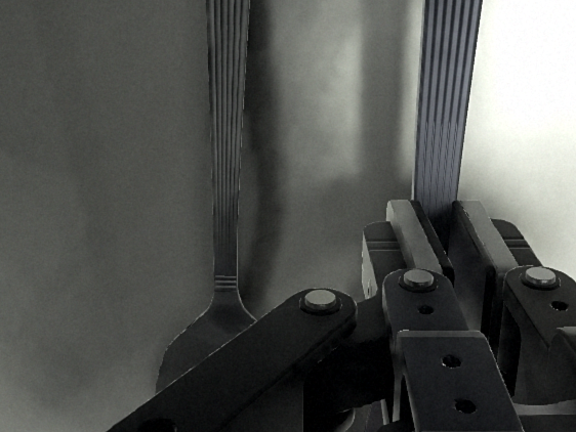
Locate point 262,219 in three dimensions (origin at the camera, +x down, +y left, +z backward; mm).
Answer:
(1, 7, -195)

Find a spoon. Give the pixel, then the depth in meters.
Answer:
[223, 3], 0.169 meters

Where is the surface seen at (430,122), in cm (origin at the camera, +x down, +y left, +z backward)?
(-2.1, -3.2, -15.2)

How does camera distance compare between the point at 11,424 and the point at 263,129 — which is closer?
the point at 263,129

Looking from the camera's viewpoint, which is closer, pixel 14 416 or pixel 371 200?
pixel 371 200

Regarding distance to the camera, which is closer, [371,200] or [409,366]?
[409,366]

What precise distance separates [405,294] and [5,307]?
0.14m

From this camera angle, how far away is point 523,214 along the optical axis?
0.19 meters

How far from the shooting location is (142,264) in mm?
201

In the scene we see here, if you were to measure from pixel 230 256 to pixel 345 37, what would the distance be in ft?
0.22

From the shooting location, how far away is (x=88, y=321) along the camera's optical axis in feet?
0.68

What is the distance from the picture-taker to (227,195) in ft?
0.60

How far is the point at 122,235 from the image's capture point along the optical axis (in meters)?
0.20

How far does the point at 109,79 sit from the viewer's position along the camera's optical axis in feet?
0.59

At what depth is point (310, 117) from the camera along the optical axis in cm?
18.3

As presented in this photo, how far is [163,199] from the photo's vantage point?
193 millimetres

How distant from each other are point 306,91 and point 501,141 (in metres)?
0.05

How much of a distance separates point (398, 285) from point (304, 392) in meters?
0.03
